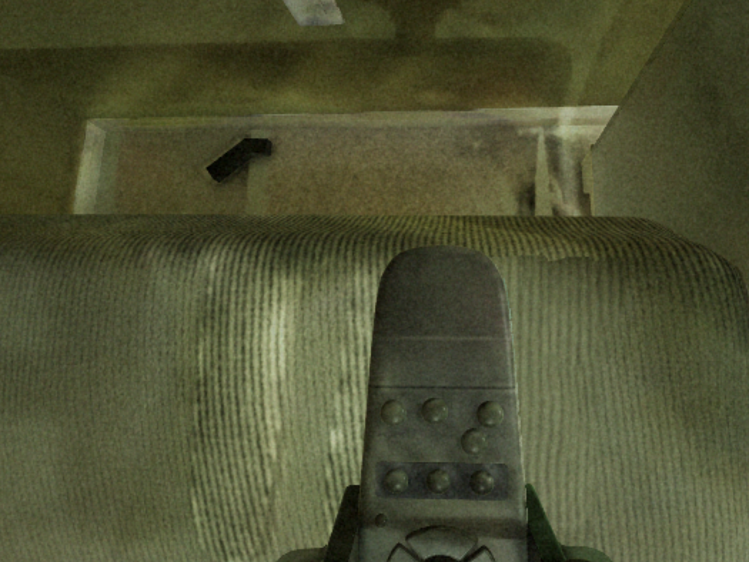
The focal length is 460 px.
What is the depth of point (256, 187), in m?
1.051
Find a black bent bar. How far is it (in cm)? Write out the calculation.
Location: (236, 156)
Opposite edges: (208, 172), (269, 141)
Size in the image = √((269 - 208)² + (172 - 141)²) = 68 px
Real size ≈ 15.6 cm
Depth = focal length × real size / size in the image = 460 × 15.6 / 68 = 105.5 cm
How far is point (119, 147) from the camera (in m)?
1.114
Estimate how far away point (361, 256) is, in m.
0.301
